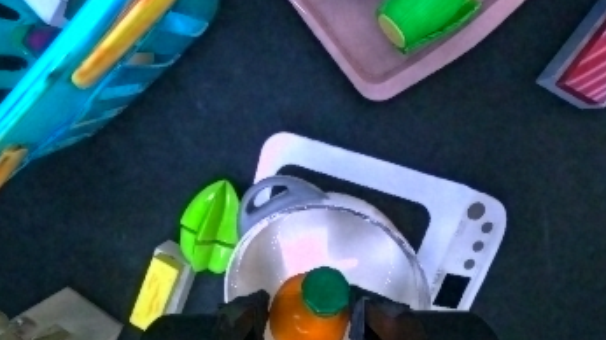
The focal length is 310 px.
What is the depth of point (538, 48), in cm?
20.7
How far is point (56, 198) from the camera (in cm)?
30.7
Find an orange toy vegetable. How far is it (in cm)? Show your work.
Position in the image: (296, 330)
Opposite edges: (270, 310), (348, 314)
Apparent span = sqrt((348 - 270)^2 + (314 - 310)^2) = 78 px
Actual span: about 3.4 cm
Depth = focal length * actual span / apparent span = 310 * 3.4 / 78 = 13.5 cm
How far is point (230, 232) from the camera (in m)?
0.244
